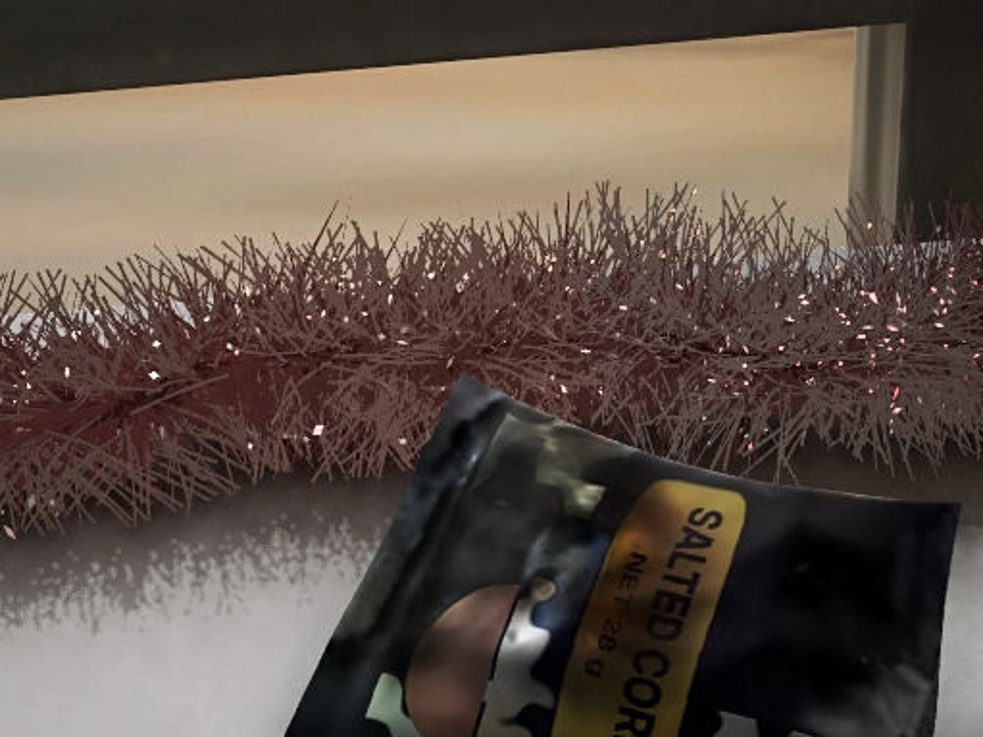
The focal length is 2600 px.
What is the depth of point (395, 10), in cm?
96.3
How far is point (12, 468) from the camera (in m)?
0.813
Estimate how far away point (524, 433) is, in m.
0.718
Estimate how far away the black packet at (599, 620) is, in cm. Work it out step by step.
True size ≈ 16.1 cm
Edges: (371, 561), (936, 709)
Apparent size = sqrt((936 - 371)^2 + (709 - 561)^2) = 584 px
Distance from the camera = focal length * true size / apparent size = 2600 * 16.1 / 584 = 71.7 cm
